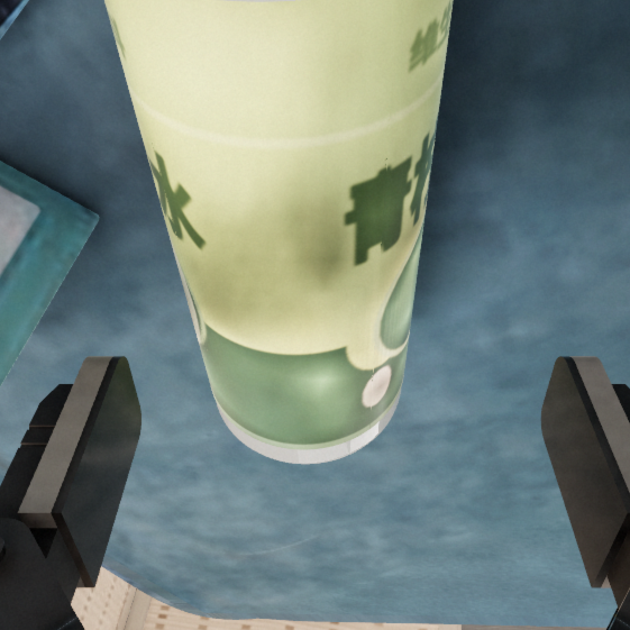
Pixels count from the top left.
Prompt: Is the spot at pixel column 492, row 238 on the left or right of the gripper as seen in the photo?
Response: I'd say right.

Prompt: Relative to my gripper, is the spot at pixel column 448, row 309 on the left or the right?
Response: It's right for the spot at pixel column 448, row 309.

Prompt: Tell me the sideways offset of the spot at pixel column 457, row 54 relative to the end effector. Answer in millimetres.
Response: Looks like 28 millimeters right.

Prompt: how much further does the gripper need to advance to be level with the spot at pixel column 457, row 54
Answer in millimetres.
Response: 57 millimeters along the approach axis.

Prompt: Camera-to-spot at pixel column 448, row 309 range? Answer in millimetres.
Response: Maybe 223 millimeters.

Prompt: Looking down the gripper's axis, how far ahead of the tips is the spot at pixel column 492, row 238? Answer in millimetres.
Response: 66 millimeters forward.

